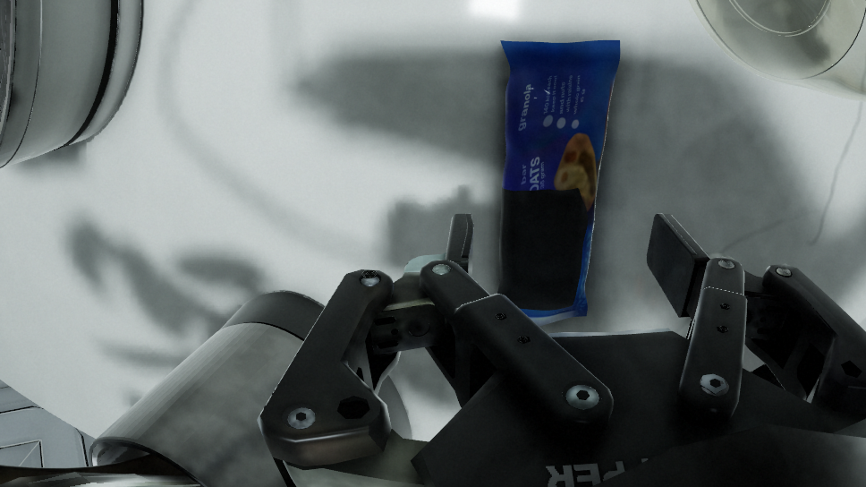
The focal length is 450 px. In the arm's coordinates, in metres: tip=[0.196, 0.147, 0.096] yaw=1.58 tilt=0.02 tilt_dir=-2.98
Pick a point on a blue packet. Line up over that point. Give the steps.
Blue packet: pixel (564, 117)
Spot straight below the gripper: (548, 198)
Error right in the picture: about 0.004 m
Error up in the picture: about 0.038 m
Picture right, in the arm's axes = (cos(yaw), sin(yaw)) = (cos(1.58), sin(1.58)) = (-0.009, 1.000)
Picture up, in the arm's axes = (-sin(yaw), cos(yaw)) = (-1.000, -0.009)
Move = error right * picture right + error up * picture up = 0.004 * (-0.009, 1.000) + 0.038 * (-1.000, -0.009) = (-0.038, 0.004) m
Target = tip + move = (0.196, 0.147) + (-0.038, 0.004) = (0.158, 0.151) m
Length of the move = sqrt((-0.038)^2 + 0.004^2) = 0.038 m
Lined up to begin with (within 0.02 m)? 0.038 >= 0.02, so no
